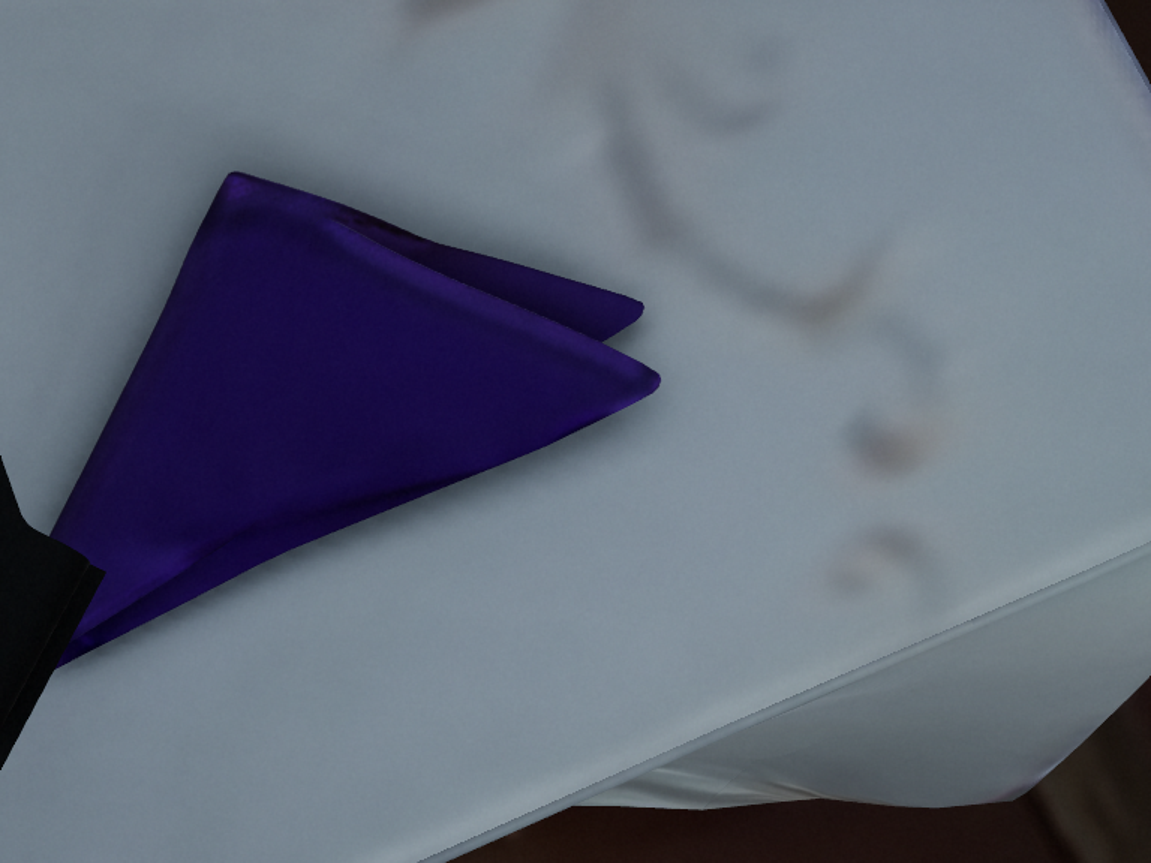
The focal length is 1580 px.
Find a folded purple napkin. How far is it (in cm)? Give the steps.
Location: (258, 343)
Endpoints: (215, 193), (364, 519)
Size in the image = √((364 - 215)² + (519 - 193)²) = 358 px
Real size ≈ 11.6 cm
Distance from the camera = focal length × real size / size in the image = 1580 × 11.6 / 358 = 51.2 cm
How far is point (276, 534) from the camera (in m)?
0.488
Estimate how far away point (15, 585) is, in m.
0.130
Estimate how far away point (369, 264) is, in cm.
50.1
